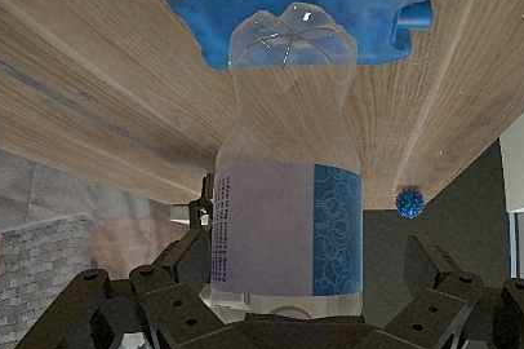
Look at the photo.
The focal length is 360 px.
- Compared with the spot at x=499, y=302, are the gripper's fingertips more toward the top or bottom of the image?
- The gripper's fingertips are closer to the top edge than the spot at x=499, y=302.
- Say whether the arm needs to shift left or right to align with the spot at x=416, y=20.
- Right, no doubt.
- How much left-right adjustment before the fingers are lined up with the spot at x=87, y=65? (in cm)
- Looks like 18.3 cm to the left.
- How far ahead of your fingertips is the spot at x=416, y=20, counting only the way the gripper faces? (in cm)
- 5.1 cm forward.
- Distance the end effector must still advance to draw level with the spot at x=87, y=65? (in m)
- Around 0.118 m to go.
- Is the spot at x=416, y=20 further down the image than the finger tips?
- No.
